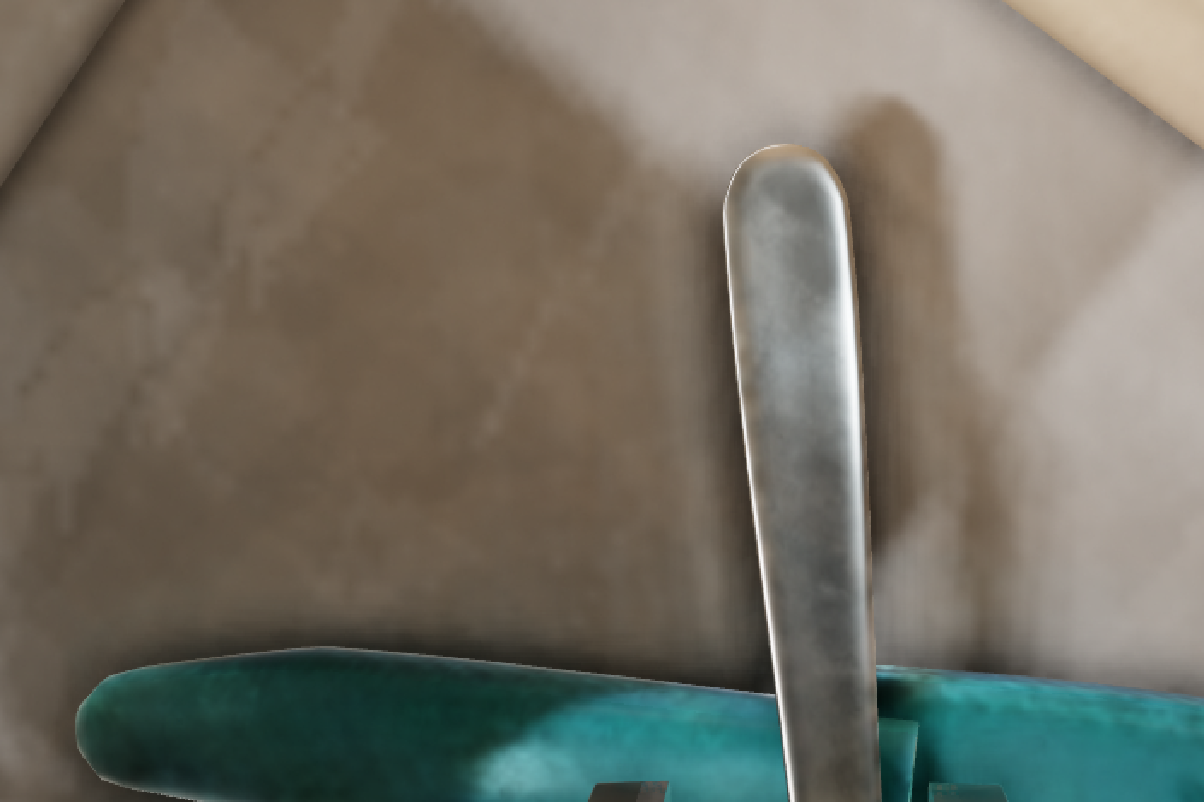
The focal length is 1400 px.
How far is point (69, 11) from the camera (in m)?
0.165
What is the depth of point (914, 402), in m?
0.155
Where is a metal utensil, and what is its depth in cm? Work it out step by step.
Pixel: (808, 320)
Endpoints: (761, 584), (872, 575)
Apparent size = √((872 − 761)² + (584 − 575)²) = 111 px
Physical size ≈ 1.1 cm
Depth = focal length × physical size ÷ apparent size = 1400 × 1.1 ÷ 111 = 13.9 cm
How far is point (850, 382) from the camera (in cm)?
14.2
